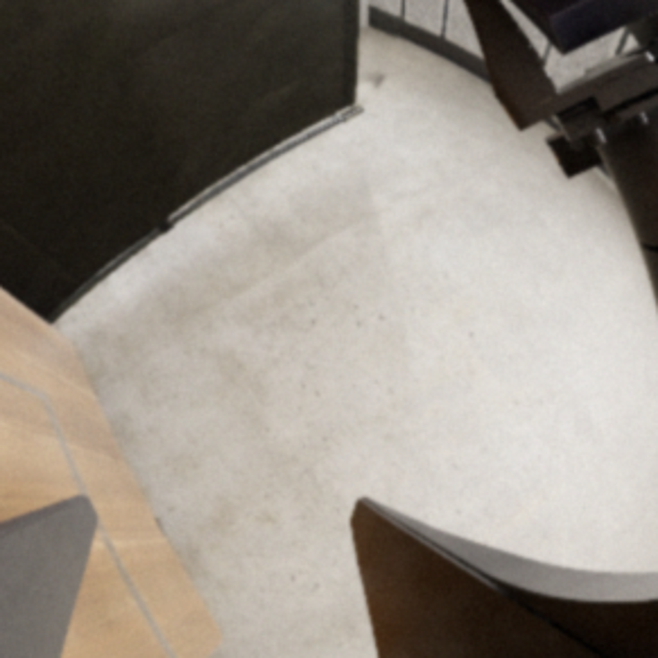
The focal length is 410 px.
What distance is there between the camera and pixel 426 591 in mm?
61

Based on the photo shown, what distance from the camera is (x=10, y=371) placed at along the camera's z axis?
47.2 centimetres

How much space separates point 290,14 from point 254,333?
0.64 m

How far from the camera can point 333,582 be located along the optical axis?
630mm

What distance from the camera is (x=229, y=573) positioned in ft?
2.06

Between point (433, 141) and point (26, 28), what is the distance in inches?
40.64

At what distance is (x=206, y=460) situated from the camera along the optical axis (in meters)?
0.72

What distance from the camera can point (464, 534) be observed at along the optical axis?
2.203 feet

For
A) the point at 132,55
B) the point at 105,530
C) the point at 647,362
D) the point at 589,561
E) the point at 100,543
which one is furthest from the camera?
the point at 647,362

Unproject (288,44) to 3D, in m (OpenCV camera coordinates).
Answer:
(-0.046, -0.550, 0.670)

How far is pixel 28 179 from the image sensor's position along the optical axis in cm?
52.7

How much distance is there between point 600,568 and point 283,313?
867 millimetres

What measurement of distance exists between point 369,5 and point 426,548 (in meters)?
1.95

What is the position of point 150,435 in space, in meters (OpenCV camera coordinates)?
(-0.350, 0.204, 0.739)

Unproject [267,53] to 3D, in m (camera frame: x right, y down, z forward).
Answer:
(-0.083, -0.527, 0.665)

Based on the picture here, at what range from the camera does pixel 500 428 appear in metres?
0.76

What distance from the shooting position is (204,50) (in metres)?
0.59

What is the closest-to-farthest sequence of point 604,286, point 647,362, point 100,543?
1. point 100,543
2. point 647,362
3. point 604,286

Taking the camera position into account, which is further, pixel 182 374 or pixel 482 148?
pixel 482 148

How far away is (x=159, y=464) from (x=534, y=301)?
0.89 metres

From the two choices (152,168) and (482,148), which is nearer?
(152,168)

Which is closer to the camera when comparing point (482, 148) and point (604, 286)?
point (604, 286)

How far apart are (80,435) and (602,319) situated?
1.15m
